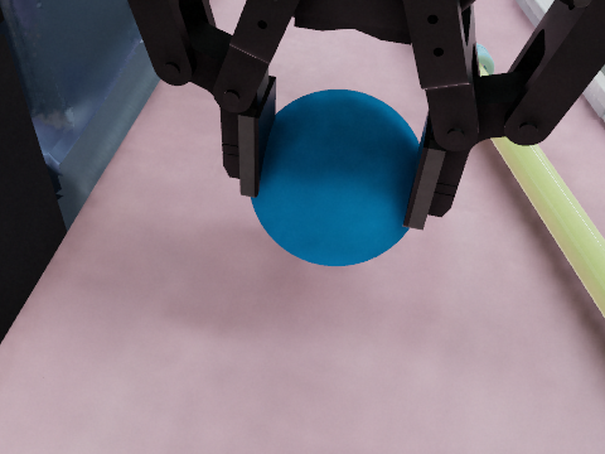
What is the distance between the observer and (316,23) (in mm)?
176

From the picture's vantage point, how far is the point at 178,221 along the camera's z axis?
317 millimetres

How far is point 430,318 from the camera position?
0.930 ft

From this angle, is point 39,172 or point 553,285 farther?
point 39,172

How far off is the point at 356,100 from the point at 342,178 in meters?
0.03

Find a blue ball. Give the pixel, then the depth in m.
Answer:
(324,162), 0.211 m

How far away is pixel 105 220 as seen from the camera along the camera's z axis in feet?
1.03

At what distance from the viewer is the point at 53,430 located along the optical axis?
244mm

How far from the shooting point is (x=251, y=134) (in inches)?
8.18

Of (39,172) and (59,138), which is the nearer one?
(39,172)

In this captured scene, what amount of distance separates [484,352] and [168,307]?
0.433ft

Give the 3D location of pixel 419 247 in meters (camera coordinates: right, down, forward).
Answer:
(0.053, 0.010, 0.310)

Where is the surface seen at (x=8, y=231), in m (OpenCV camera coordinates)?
(-0.210, 0.003, 0.473)

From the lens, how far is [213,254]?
0.30m

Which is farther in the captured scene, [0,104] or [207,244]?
[0,104]

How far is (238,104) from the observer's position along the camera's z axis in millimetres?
199

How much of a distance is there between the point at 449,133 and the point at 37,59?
0.43 m
